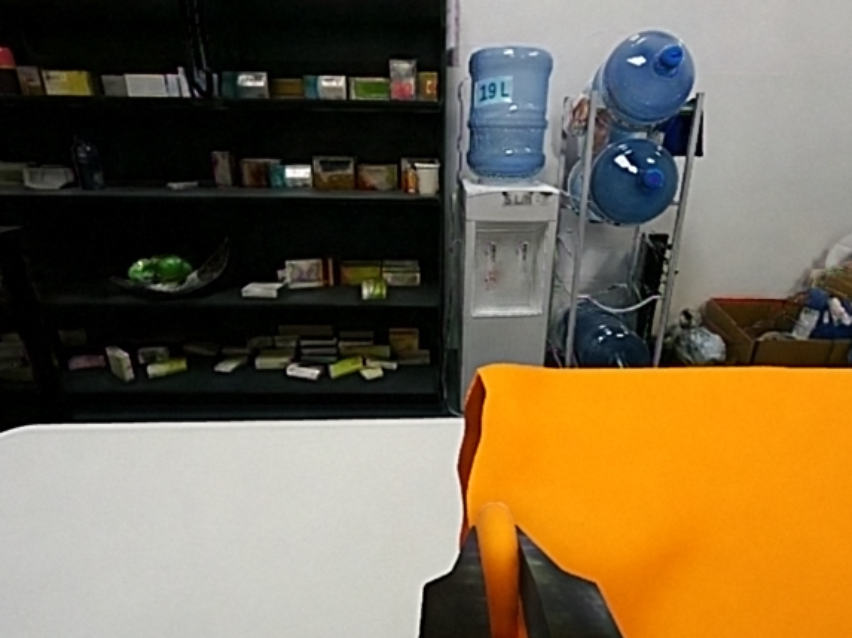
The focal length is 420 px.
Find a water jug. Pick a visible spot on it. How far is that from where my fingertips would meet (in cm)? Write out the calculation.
Where the fingertips would meet: pixel (492, 529), depth ≈ 11.7 cm
Water jug: pixel (625, 179), depth ≈ 131.8 cm
Ahead = object depth − fingertip depth = 131.8 − 11.7 = 120.1 cm
Right of the fingertips ≈ 53.6 cm
Down from the fingertips ≈ -33.4 cm
Total distance = √(ahead² + right² + down²) = √(120.1² + 53.6² + (-33.4)²) = 135.7 cm
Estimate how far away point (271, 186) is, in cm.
153.2
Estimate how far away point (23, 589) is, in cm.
25.5
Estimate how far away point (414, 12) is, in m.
1.395
